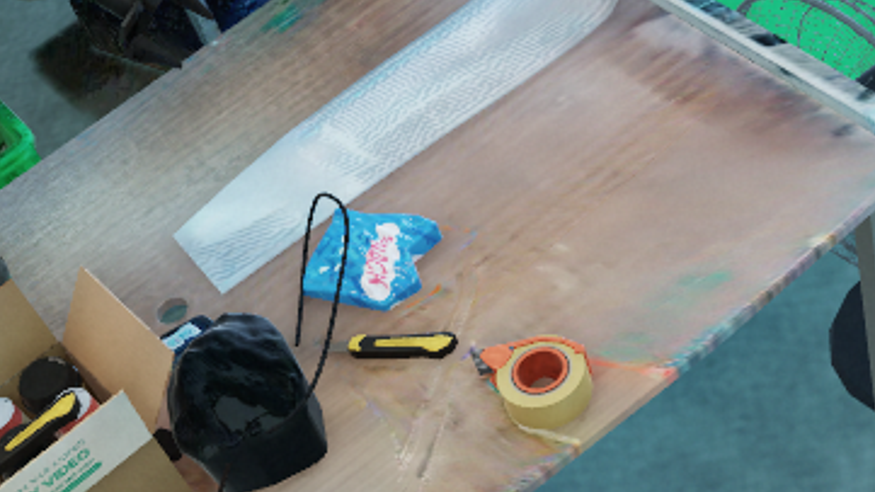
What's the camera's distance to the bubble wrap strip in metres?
2.53 meters
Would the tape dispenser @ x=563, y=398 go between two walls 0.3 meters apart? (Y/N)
Y
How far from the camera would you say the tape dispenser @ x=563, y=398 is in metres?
2.12 meters
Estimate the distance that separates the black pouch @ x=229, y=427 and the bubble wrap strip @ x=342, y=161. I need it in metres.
0.55 meters
